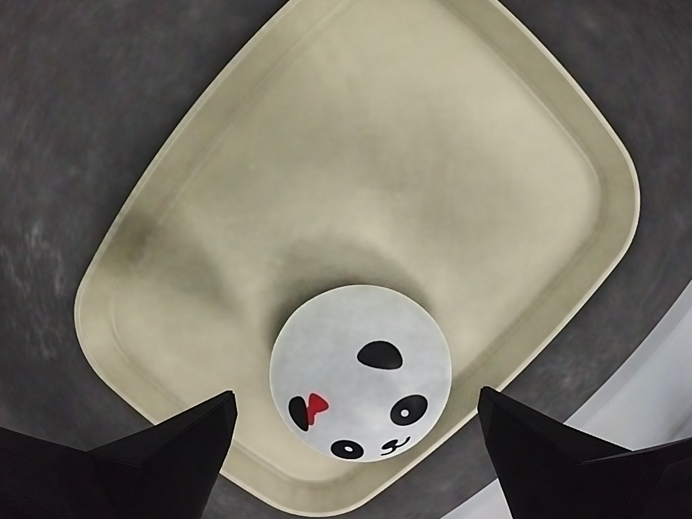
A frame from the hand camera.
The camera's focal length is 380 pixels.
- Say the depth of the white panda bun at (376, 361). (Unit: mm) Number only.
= 112
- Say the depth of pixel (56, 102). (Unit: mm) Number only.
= 140
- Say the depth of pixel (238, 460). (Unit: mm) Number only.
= 164
